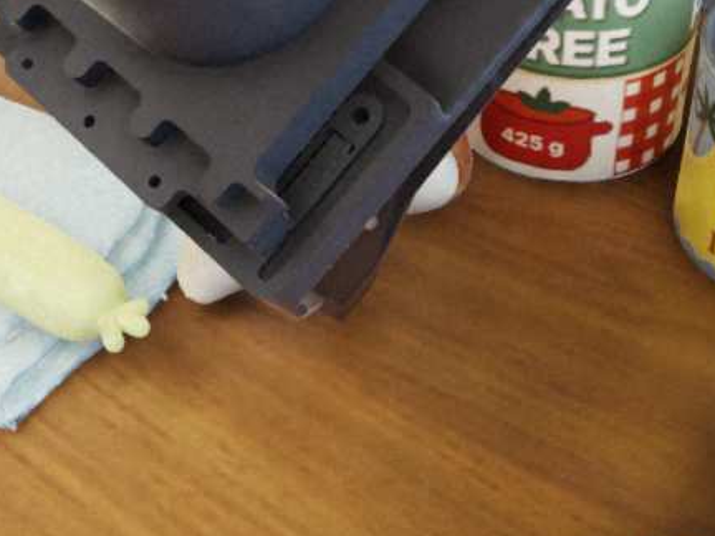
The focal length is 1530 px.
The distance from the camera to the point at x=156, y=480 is 0.34 m.
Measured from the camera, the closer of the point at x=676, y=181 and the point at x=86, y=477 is the point at x=86, y=477.
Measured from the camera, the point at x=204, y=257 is 0.36 m away.
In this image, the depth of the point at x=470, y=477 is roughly 0.34 m.
